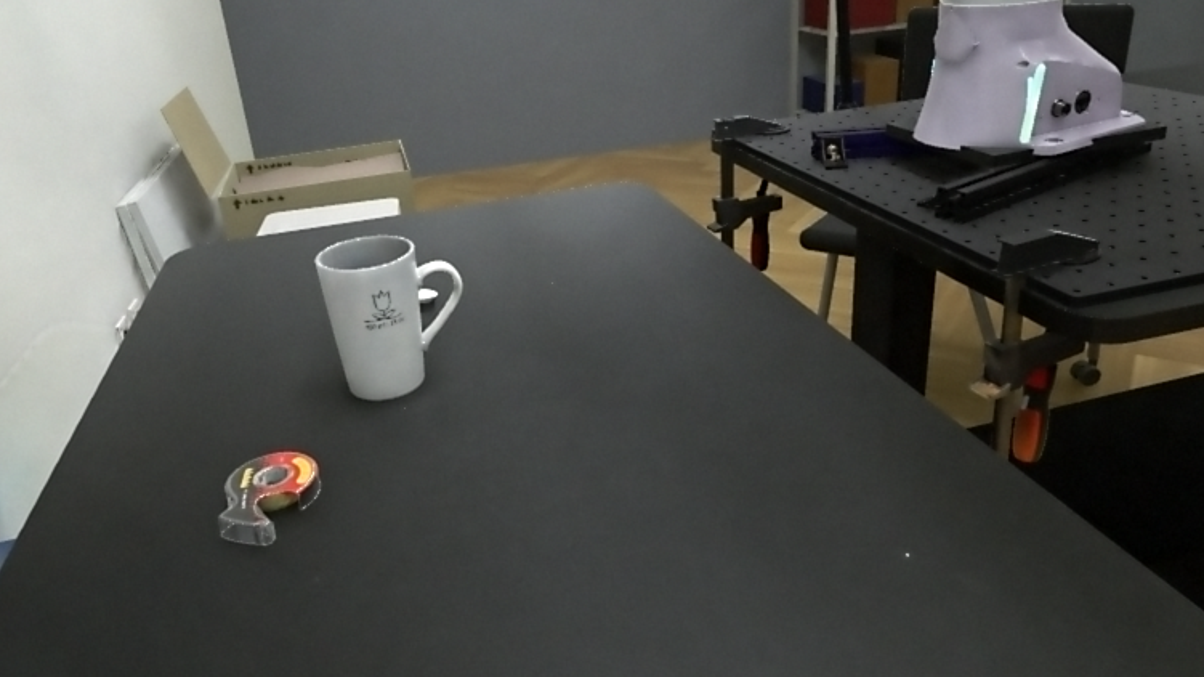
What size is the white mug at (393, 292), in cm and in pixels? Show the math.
Real size ≈ 14.1 cm
Edges: (378, 235), (418, 386)
Size in the image = √((418 - 378)² + (386 - 235)²) = 156 px
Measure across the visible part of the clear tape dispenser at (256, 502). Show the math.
Real size ≈ 8.6 cm
Edges: (224, 537), (304, 454)
Size in the image = √((304 - 224)² + (537 - 454)²) = 115 px
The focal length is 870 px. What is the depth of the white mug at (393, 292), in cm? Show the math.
Depth = focal length · real size / size in the image = 870 · 14.1 / 156 = 78.6 cm
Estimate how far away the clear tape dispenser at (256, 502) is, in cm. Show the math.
Depth = focal length · real size / size in the image = 870 · 8.6 / 115 = 65.1 cm
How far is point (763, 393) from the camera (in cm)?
72.1
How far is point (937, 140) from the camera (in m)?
0.904
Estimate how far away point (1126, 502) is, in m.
1.262
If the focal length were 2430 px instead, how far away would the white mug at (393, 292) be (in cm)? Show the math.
Depth = focal length · real size / size in the image = 2430 · 14.1 / 156 = 219.6 cm
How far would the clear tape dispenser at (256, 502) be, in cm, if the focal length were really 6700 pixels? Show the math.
Depth = focal length · real size / size in the image = 6700 · 8.6 / 115 = 501.0 cm
